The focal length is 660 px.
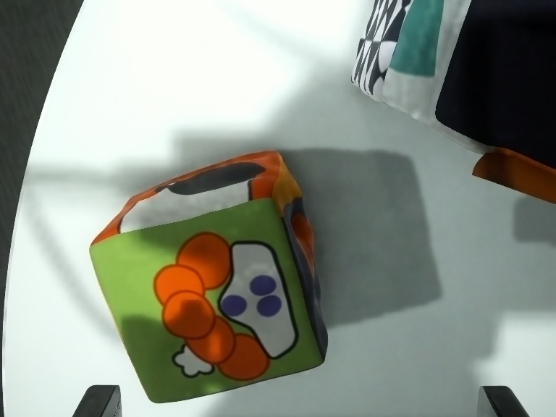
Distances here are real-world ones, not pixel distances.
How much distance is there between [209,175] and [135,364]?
8.6cm

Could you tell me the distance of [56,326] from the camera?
1.141 ft

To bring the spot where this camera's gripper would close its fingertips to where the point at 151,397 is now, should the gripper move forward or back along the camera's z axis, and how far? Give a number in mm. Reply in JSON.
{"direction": "forward", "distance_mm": 101}

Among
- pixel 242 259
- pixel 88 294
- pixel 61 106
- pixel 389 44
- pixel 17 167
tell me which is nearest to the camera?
pixel 389 44

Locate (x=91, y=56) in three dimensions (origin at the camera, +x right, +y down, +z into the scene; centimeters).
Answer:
(-8.8, -7.2, 31.1)

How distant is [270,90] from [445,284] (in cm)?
13.4

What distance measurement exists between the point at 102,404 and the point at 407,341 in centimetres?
23.2

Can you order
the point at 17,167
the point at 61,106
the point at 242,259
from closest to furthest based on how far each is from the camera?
1. the point at 242,259
2. the point at 61,106
3. the point at 17,167

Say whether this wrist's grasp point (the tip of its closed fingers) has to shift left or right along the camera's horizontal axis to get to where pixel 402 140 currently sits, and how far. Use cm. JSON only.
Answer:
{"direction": "right", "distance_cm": 5.6}

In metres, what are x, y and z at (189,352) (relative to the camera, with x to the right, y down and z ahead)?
(-0.036, 0.058, 0.264)

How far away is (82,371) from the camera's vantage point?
0.355 m

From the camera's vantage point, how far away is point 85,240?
0.335 metres

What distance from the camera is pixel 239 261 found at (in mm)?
253

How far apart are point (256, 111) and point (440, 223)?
10.8 cm

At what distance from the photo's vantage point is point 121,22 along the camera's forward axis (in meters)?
0.307

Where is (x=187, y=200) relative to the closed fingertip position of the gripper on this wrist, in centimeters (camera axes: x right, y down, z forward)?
(-4.1, -5.0, 9.2)

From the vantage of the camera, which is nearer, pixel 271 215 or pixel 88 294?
pixel 271 215

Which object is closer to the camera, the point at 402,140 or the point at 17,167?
the point at 402,140

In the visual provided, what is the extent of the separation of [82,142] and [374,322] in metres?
0.175

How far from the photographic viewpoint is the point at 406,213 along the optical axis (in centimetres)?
33.0

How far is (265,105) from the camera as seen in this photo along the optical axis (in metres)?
0.316

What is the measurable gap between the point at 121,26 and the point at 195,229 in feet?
0.384

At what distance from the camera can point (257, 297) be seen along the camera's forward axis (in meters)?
0.257

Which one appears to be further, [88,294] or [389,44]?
[88,294]

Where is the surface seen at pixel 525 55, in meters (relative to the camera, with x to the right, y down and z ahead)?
(0.057, -0.035, 0.152)

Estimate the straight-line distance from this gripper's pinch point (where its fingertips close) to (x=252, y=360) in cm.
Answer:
9.6

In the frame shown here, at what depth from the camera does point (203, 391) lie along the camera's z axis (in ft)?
0.884
